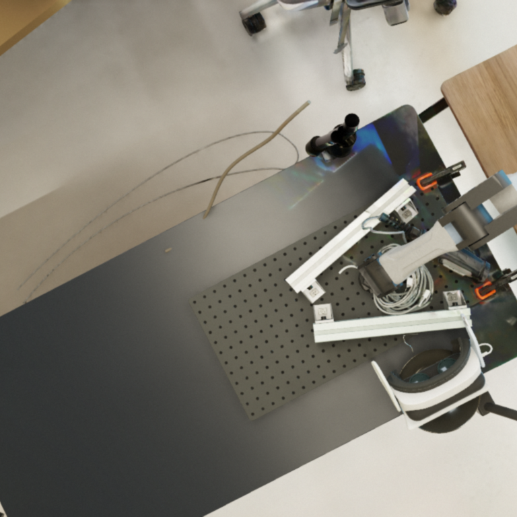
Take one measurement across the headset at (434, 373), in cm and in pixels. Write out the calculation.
Real size ≈ 20.1 cm
Edges: (390, 397), (479, 349)
Size in the image = √((479 − 390)² + (397 − 349)²) = 101 px
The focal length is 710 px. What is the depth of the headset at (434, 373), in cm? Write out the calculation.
Distance from the camera = focal length × real size ÷ size in the image = 710 × 20.1 ÷ 101 = 141.3 cm
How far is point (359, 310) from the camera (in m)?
1.536
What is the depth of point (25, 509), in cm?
156.7
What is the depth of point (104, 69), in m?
2.375
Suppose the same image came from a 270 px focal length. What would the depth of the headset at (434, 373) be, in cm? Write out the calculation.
Distance from the camera = focal length × real size ÷ size in the image = 270 × 20.1 ÷ 101 = 53.7 cm
